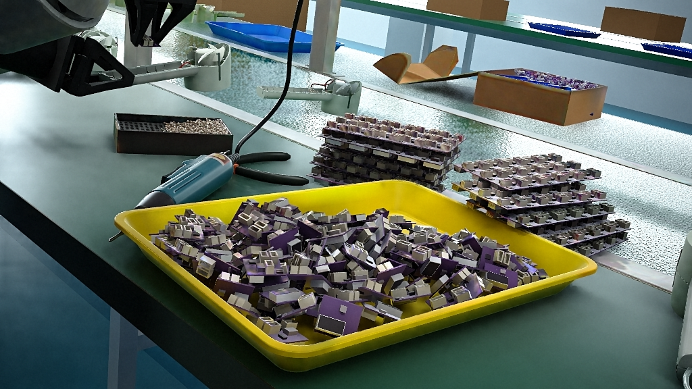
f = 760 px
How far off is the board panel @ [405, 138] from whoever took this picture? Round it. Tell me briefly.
Roughly 32 in.
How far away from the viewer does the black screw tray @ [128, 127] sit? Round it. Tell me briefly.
About 37 in from the camera.
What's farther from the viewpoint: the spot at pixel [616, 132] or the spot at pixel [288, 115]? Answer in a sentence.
That would be the spot at pixel [616, 132].
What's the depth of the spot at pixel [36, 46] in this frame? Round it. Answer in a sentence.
The camera is 33 in from the spot at pixel [36, 46].
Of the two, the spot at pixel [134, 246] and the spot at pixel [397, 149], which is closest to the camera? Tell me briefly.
Going with the spot at pixel [134, 246].
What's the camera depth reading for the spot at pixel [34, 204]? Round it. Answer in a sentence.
It's roughly 27 in from the lens.
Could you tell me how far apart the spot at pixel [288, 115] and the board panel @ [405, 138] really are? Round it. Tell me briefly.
About 17 in, straight-line.
